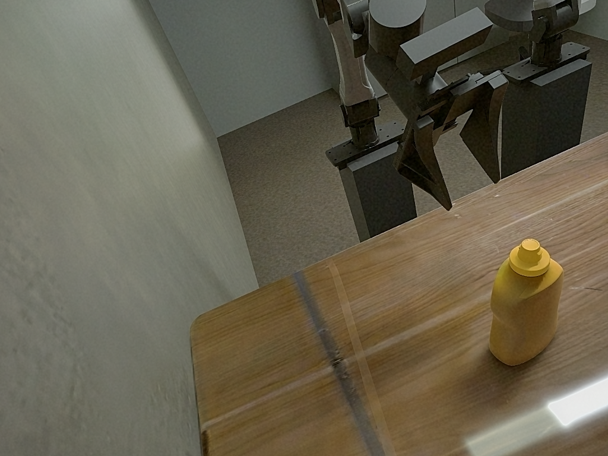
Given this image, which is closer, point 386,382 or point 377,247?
point 386,382

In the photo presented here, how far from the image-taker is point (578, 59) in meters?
1.044

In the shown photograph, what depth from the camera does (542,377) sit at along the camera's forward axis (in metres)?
0.543

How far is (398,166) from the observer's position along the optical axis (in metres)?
0.506

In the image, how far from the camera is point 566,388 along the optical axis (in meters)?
0.526

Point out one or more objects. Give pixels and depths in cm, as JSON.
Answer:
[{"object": "yellow mustard bottle", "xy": [531, 305], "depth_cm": 48.0}]

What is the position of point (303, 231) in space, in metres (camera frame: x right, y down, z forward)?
(-0.002, 0.020, 2.216)

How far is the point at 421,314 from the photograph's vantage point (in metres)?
0.660

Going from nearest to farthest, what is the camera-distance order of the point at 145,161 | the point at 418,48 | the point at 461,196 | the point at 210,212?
the point at 418,48, the point at 145,161, the point at 210,212, the point at 461,196

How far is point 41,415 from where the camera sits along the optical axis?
13.70 inches

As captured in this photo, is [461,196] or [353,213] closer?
[353,213]

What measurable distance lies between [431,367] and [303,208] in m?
1.802

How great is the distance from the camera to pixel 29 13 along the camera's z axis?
2.248ft

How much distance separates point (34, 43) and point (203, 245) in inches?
26.49

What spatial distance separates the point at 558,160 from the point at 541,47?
0.371 m

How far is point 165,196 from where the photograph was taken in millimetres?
1033

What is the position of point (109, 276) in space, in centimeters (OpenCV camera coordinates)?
(-26.3, 6.6, 56.9)

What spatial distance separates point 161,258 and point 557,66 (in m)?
1.032
